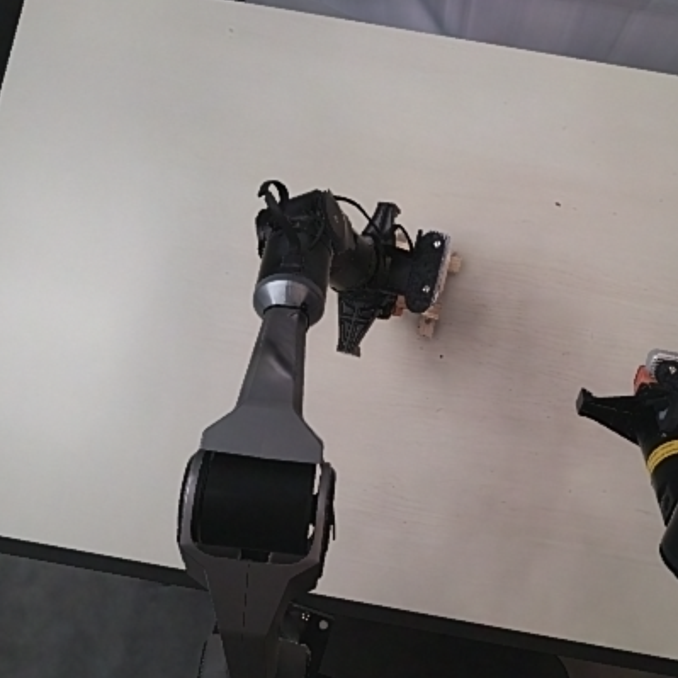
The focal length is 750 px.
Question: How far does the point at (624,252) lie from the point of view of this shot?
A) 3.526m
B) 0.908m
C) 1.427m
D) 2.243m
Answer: B

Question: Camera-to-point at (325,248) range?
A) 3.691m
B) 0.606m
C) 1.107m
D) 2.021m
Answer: B

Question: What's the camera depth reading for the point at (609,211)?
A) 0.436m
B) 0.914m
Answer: B

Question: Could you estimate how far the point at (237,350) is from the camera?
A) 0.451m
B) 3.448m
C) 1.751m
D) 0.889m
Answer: D

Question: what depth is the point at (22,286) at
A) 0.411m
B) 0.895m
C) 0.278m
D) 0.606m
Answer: B

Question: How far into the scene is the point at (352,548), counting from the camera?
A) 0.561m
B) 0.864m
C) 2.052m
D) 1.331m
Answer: B

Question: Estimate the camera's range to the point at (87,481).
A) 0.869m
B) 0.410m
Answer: A

